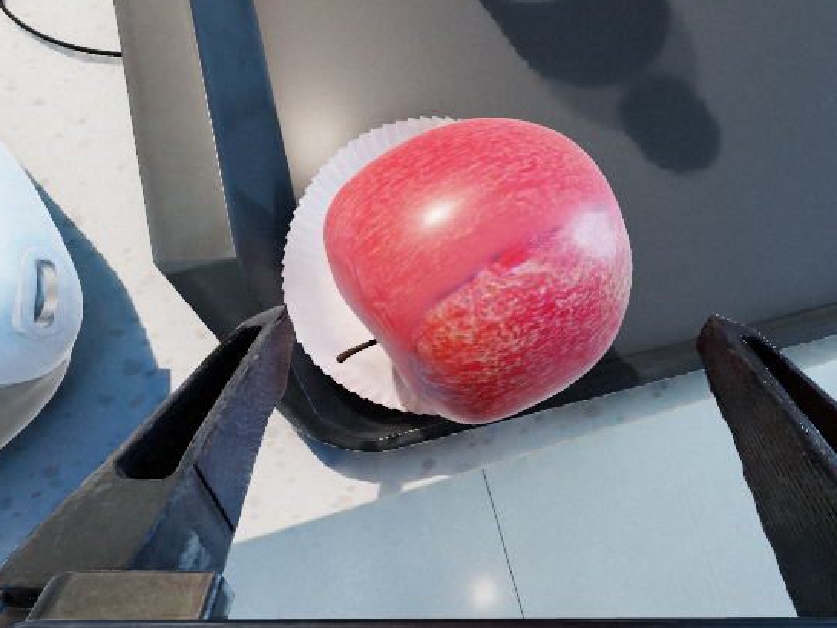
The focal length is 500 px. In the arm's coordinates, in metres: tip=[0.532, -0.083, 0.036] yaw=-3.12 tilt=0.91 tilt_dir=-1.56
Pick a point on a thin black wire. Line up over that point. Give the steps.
Thin black wire: at (86, 49)
Spot straight below the gripper: (489, 358)
Error right in the picture ≈ -0.156 m
Error up in the picture ≈ 0.121 m
Picture right, in the arm's axes = (cos(yaw), sin(yaw)) = (cos(-3.12), sin(-3.12)) = (-1.000, -0.022)
Picture up, in the arm's axes = (-sin(yaw), cos(yaw)) = (0.022, -1.000)
Move = error right * picture right + error up * picture up = -0.156 * (-1.000, -0.022) + 0.121 * (0.022, -1.000) = (0.159, -0.118) m
Target = tip + move = (0.532, -0.083) + (0.159, -0.118) = (0.691, -0.201) m
Length of the move = sqrt(0.159^2 + (-0.118)^2) = 0.198 m
Lined up already (within 0.02 m)? 0.198 >= 0.02, so no
